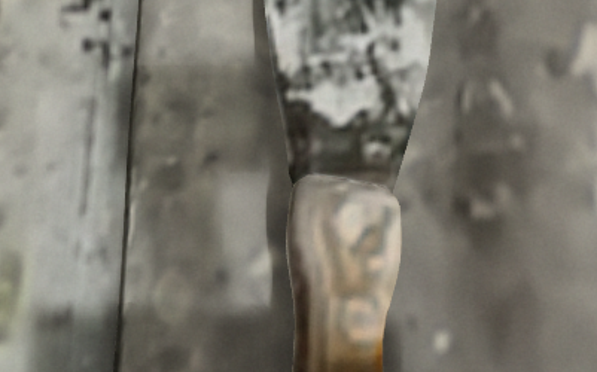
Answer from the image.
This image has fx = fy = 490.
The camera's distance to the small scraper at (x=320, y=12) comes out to 12.1 cm.
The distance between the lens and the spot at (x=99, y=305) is 15.9 cm.
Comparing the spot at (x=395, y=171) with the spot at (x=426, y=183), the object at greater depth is the spot at (x=426, y=183).
